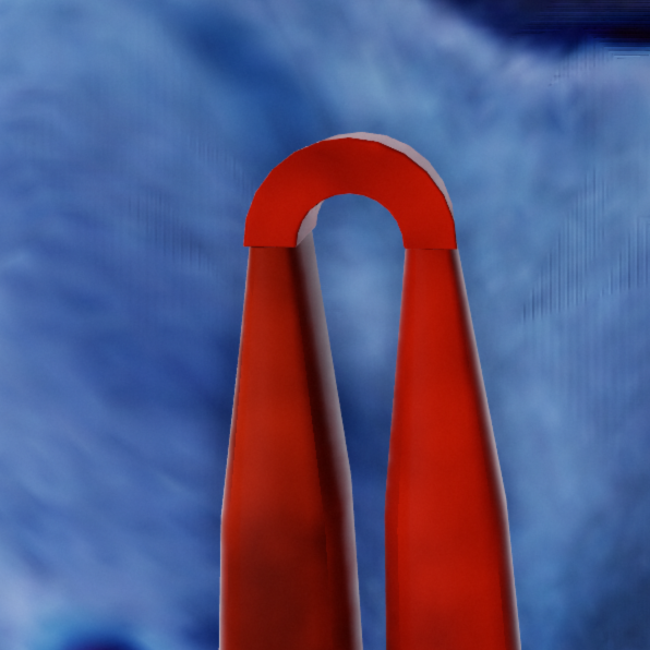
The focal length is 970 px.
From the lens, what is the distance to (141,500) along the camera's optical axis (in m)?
0.072

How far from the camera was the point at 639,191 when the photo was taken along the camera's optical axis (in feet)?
0.231

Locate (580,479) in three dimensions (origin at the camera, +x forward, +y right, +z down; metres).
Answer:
(0.079, 0.022, 0.013)

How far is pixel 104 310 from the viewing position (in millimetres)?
67

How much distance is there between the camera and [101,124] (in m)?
0.070

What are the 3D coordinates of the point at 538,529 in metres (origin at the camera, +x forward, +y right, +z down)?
(0.084, 0.019, 0.018)

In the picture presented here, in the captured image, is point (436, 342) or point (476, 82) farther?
point (476, 82)

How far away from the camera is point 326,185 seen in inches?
2.25

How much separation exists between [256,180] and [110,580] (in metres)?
0.033

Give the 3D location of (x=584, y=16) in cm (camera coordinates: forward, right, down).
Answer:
(8.0, 2.2, -2.6)

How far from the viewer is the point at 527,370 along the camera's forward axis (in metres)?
0.078

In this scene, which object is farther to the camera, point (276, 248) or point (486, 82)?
point (486, 82)

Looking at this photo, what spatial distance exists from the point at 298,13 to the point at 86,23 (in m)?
0.017

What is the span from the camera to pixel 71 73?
70mm

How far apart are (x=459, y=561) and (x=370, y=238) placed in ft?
0.102

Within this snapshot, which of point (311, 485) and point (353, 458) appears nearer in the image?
point (311, 485)

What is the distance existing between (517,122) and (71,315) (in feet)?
0.124

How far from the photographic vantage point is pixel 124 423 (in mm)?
69

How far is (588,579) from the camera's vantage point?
8.4 cm

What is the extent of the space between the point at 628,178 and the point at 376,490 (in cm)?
3.4
